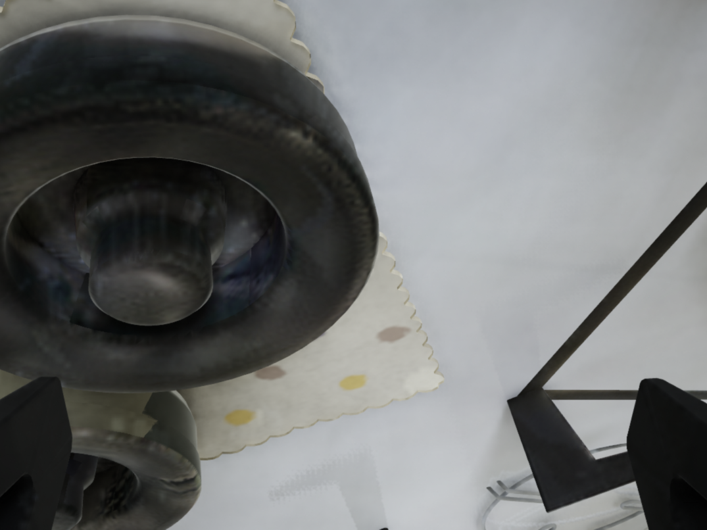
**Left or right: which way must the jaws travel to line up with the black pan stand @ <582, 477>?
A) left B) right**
B)

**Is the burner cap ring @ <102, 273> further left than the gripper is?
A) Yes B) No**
A)

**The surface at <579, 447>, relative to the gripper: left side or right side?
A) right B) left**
A)

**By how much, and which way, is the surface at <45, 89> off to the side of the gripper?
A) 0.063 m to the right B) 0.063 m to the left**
B)

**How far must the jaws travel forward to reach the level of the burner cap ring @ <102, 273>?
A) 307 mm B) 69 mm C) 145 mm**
B)

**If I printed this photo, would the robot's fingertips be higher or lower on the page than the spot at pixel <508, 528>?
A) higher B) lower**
A)

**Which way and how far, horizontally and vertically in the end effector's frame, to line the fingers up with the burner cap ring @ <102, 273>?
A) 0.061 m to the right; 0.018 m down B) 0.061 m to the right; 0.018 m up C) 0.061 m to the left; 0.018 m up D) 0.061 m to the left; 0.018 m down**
D)

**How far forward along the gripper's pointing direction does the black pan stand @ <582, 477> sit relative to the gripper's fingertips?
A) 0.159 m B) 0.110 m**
A)

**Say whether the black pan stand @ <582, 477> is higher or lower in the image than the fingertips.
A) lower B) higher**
A)

